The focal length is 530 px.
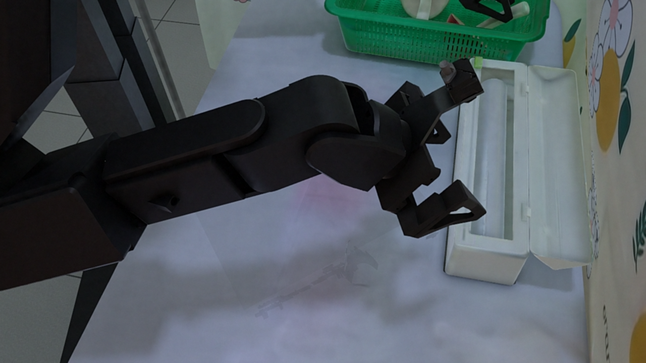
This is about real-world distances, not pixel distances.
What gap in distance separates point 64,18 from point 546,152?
0.610m

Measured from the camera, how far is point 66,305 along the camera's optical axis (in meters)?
1.492

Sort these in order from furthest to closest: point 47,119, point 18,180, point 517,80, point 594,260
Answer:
point 47,119
point 517,80
point 594,260
point 18,180

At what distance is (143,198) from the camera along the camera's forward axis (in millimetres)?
454

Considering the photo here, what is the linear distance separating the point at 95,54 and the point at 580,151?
0.639 m

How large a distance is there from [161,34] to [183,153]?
1.991 m

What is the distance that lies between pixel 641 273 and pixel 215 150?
0.332 meters

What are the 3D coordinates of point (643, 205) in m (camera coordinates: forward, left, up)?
(0.381, -0.231, -0.018)

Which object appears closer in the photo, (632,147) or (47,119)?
(632,147)

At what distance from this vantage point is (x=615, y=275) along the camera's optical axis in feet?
1.503

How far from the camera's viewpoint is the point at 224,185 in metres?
0.448

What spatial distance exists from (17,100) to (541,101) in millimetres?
681

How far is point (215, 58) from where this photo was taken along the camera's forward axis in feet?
4.499

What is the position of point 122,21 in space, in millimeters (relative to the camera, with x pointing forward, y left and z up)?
(732, 277, 222)

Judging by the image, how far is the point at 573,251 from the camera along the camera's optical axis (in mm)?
627

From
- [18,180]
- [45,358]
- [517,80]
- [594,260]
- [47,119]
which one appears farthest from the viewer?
[47,119]

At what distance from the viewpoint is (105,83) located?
0.695m

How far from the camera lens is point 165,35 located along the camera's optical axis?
222.7cm

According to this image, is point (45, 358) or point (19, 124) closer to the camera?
point (19, 124)

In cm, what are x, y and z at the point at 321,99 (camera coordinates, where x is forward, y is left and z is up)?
(42.3, 0.1, 6.6)

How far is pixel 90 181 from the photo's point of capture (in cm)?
43.5

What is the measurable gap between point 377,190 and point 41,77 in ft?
0.963
